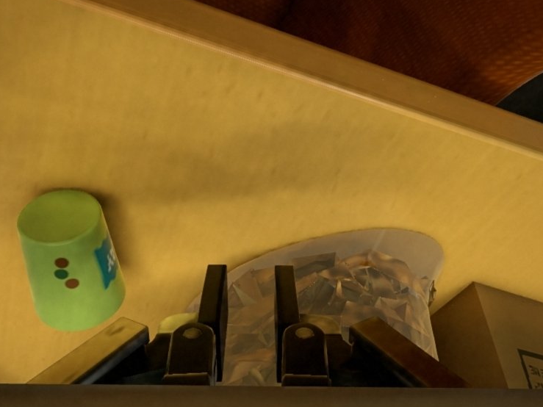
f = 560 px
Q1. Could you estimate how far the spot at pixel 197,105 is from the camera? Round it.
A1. The spot at pixel 197,105 sits about 23 cm away.

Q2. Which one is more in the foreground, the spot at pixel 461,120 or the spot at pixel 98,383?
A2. The nearer one is the spot at pixel 98,383.

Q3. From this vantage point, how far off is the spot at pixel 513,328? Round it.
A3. 30 cm.

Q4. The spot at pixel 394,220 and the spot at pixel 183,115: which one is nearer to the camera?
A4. Looks like the spot at pixel 183,115.

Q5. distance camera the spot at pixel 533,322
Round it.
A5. Maybe 32 cm.

